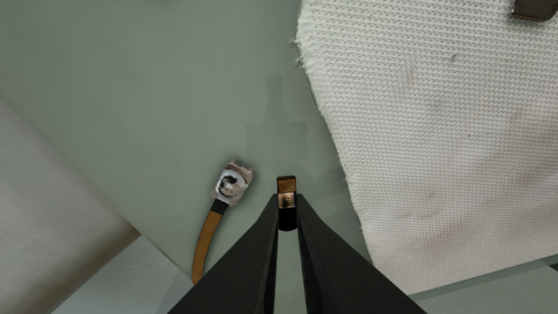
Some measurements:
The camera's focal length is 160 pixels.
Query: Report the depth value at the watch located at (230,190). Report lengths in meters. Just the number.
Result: 0.140
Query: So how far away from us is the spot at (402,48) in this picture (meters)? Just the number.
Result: 0.110
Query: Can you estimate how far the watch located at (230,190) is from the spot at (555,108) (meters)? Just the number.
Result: 0.269
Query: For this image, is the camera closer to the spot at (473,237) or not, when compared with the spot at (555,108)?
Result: No.
